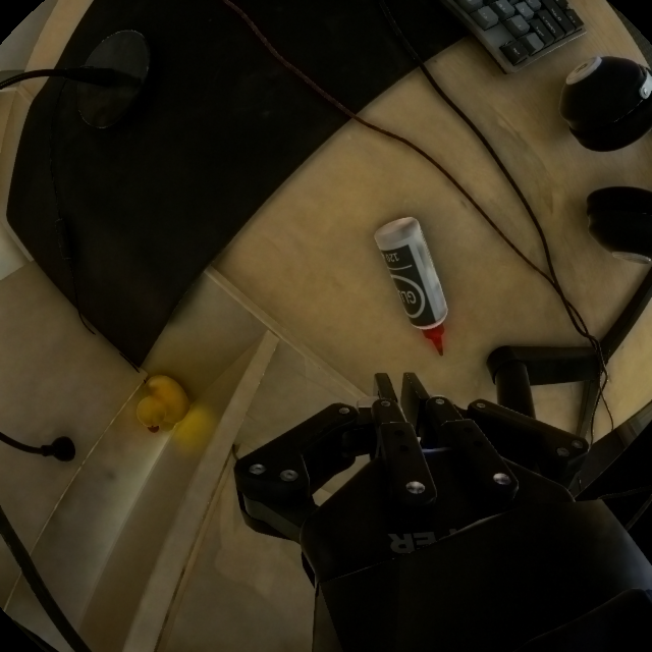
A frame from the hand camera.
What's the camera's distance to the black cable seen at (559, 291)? 24.9 centimetres
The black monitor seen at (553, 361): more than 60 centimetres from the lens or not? nope
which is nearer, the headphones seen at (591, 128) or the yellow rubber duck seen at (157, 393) the headphones
